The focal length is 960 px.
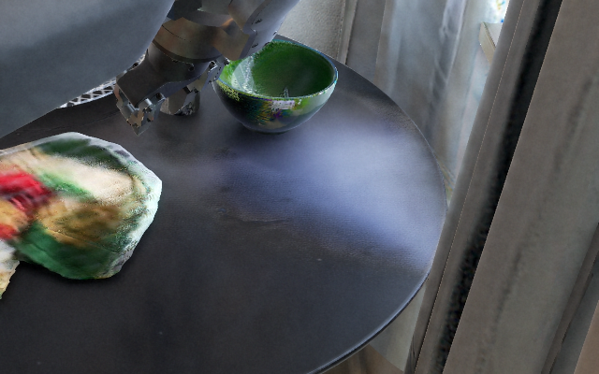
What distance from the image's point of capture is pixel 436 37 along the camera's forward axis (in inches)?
42.67

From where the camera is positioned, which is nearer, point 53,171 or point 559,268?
point 559,268

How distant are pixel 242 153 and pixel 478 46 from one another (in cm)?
28.4

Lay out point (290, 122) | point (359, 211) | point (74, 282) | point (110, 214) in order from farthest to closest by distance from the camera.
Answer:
point (290, 122), point (359, 211), point (110, 214), point (74, 282)

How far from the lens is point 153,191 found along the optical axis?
909 mm

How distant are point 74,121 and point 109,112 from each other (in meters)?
0.04

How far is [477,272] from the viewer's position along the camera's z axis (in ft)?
1.94

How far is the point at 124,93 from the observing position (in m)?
0.74

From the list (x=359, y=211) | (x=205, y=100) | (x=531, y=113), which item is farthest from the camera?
(x=205, y=100)

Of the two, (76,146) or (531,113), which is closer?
(531,113)

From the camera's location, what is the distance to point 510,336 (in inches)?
22.69

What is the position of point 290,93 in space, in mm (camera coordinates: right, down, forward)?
(-10, -103, 1063)

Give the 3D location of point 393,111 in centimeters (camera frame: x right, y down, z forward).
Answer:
(10.7, -8.5, 109.3)

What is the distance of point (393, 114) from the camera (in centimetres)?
108.8

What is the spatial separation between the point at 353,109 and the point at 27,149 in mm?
361

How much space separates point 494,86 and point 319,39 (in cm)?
66.0

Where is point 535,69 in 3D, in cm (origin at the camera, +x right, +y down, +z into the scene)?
(14.1, -7.0, 57.4)

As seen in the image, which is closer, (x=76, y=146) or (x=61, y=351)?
(x=61, y=351)

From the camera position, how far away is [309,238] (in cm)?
88.4

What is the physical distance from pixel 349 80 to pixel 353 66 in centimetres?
19.1

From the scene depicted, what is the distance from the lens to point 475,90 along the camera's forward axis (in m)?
1.06

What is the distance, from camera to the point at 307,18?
4.209ft

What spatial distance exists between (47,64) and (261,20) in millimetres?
158
